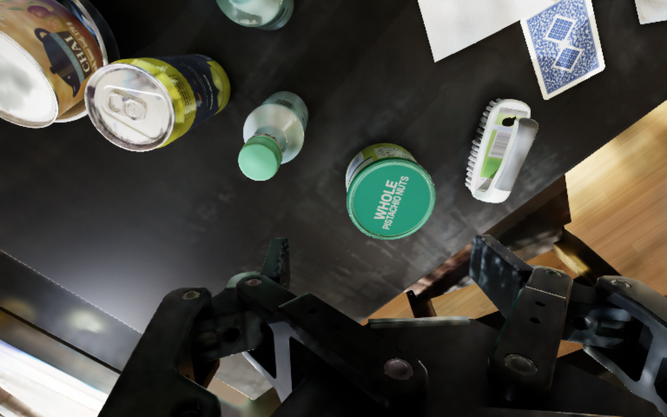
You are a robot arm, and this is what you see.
(1) Work out how far the spot at pixel (470, 269) is from the camera's viewpoint. A rough figure will do.
Solution: 16 centimeters
(2) Tell me the distance between the can at (166, 96) and the bottle at (287, 127). A rough figure will do.
Solution: 8 centimeters
(3) Where along the depth axis is the scrub brush at (500, 132), counting from the camera? A rough figure will do.
Solution: 35 centimeters
(4) Need depth of the can at (166, 96) from the camera. A rough figure will do.
Solution: 22 centimeters
(5) What's the camera's distance to the bottle at (287, 127)? A rough figure will do.
Solution: 26 centimeters
(6) Say which is nearer to the lens: the spot at pixel (517, 342) or the spot at pixel (486, 145).
Solution: the spot at pixel (517, 342)
(7) How far off is the green container at (407, 195) from whoever took this picture? A rough figure will do.
Solution: 34 centimeters
